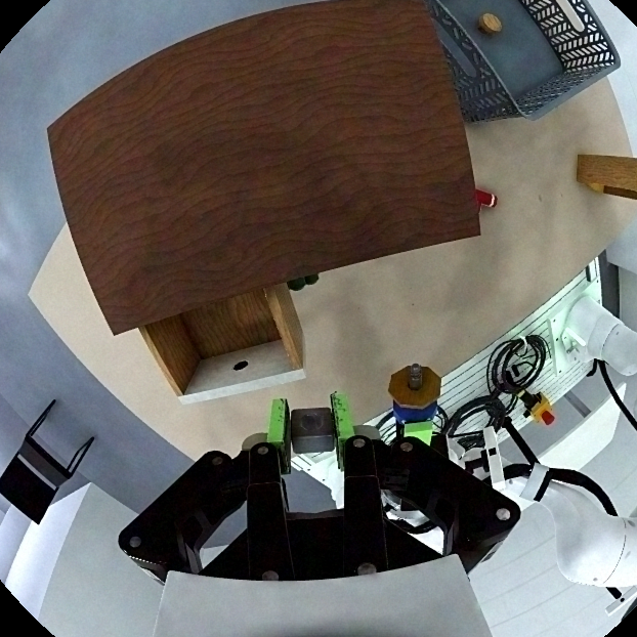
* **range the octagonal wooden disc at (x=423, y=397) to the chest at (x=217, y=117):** 224 mm.
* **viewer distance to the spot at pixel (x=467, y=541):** 61 mm.
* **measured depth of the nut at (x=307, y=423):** 153 mm.
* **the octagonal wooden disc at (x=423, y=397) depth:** 206 mm.
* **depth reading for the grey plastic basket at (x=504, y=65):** 249 mm.
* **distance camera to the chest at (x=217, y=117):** 110 mm.
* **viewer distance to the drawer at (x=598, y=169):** 271 mm.
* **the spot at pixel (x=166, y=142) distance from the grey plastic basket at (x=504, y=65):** 475 mm.
